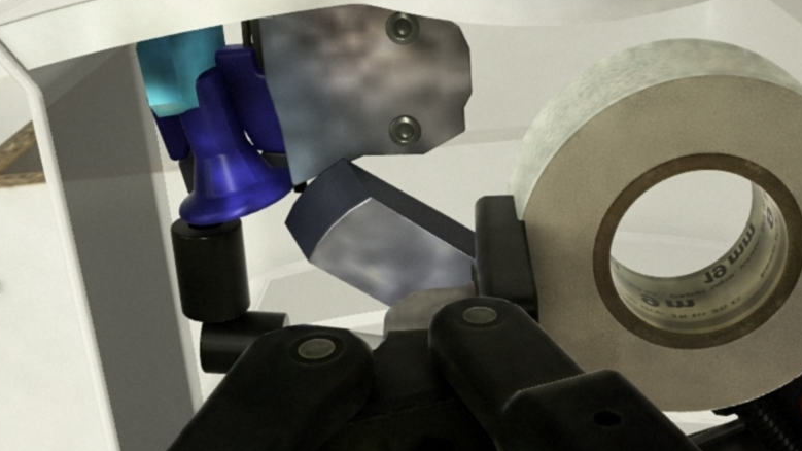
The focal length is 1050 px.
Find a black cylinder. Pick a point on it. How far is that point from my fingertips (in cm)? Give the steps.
Where the fingertips would meet: at (675, 238), depth ~ 16.9 cm
Black cylinder: at (215, 289), depth ~ 19.8 cm
Ahead = object depth - fingertip depth = 19.8 - 16.9 = 2.9 cm
Right of the fingertips ~ -8.1 cm
Down from the fingertips ~ 0.9 cm
Straight-line distance = sqrt(ahead**2 + right**2 + down**2) = sqrt(2.9**2 + (-8.1)**2 + 0.9**2) = 8.7 cm
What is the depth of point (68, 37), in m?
0.149
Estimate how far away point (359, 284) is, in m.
0.193
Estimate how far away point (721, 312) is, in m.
0.162
